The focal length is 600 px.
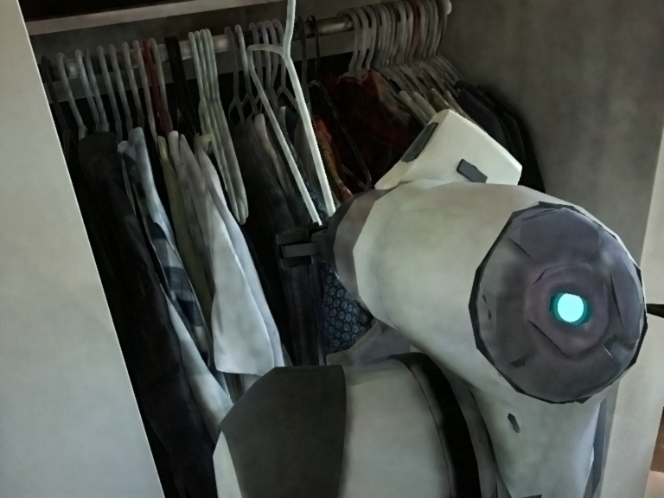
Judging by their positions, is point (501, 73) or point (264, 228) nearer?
point (501, 73)

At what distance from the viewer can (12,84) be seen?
443 millimetres

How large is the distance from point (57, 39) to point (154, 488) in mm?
766

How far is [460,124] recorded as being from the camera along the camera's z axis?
360 millimetres

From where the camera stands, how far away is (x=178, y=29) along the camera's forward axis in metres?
1.104

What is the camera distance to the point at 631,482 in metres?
1.113

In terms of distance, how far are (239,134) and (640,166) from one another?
66.8 centimetres

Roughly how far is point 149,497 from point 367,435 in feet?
1.590

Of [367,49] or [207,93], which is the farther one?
[367,49]

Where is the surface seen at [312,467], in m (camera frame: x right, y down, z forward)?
(-0.008, 0.085, 0.236)

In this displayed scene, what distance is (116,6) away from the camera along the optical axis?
878 millimetres

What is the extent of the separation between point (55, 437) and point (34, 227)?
0.210 m

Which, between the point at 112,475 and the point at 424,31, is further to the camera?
the point at 424,31

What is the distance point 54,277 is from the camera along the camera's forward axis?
50.9cm

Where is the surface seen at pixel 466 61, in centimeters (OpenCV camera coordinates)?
(24.0, -33.5, 108.1)

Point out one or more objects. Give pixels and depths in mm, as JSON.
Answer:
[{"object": "empty clothes hanger", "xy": [322, 89], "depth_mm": 1001}, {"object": "checked shirt", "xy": [169, 274], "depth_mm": 764}, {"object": "dark coat", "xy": [125, 244], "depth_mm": 733}, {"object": "olive green shirt", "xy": [181, 229], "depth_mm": 774}, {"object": "empty white hanger", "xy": [294, 76], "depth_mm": 595}]

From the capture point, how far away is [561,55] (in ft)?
2.906

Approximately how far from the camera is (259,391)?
268 millimetres
